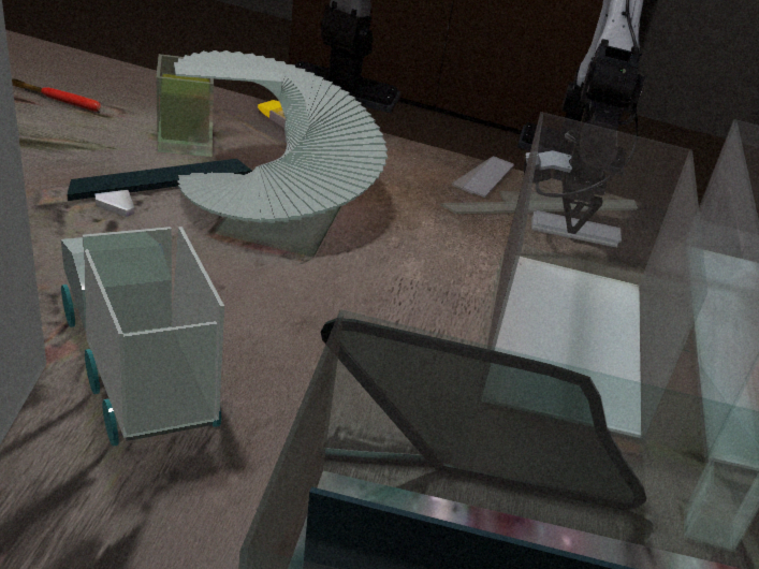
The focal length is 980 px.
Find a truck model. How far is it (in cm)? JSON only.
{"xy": [115, 268], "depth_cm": 112.4}
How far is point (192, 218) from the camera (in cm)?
146.1
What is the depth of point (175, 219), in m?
1.450
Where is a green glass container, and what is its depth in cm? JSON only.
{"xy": [179, 110], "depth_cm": 153.4}
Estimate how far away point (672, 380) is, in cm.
142.4
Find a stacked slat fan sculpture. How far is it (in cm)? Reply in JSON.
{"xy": [319, 187], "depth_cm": 144.7}
